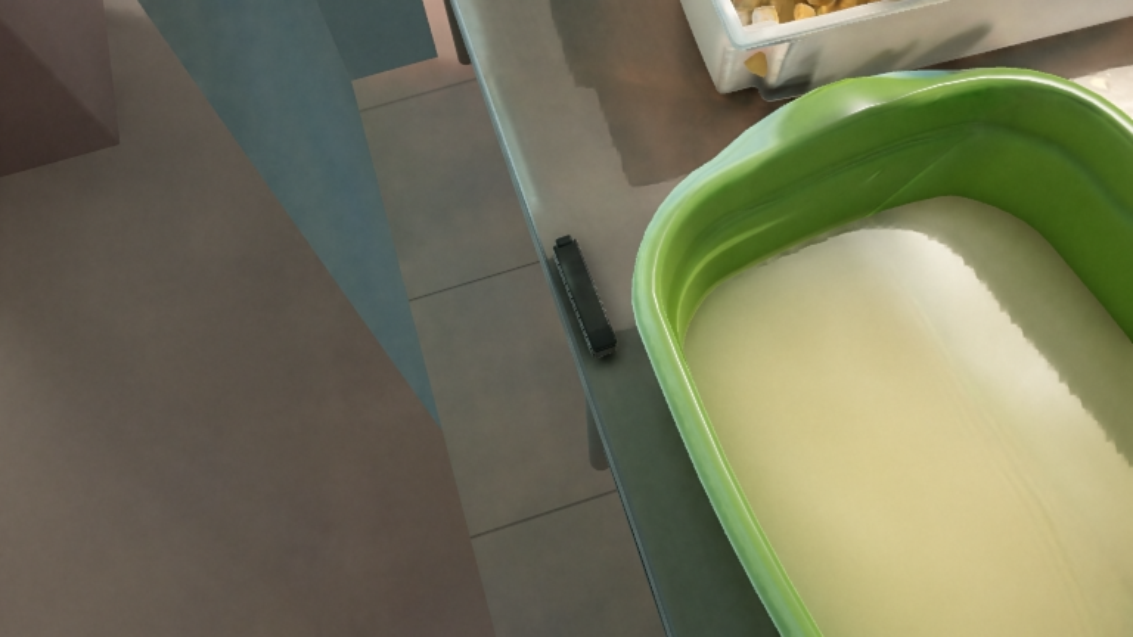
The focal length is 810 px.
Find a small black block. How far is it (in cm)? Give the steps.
Pixel: (574, 270)
Endpoints: (560, 237), (606, 353)
Size in the image = √((606 − 560)² + (353 − 237)²) = 125 px
Real size ≈ 8.9 cm
Distance = focal length × real size ÷ size in the image = 810 × 8.9 ÷ 125 = 57.7 cm
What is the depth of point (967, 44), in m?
0.613
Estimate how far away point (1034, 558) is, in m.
0.441
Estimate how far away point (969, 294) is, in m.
0.501
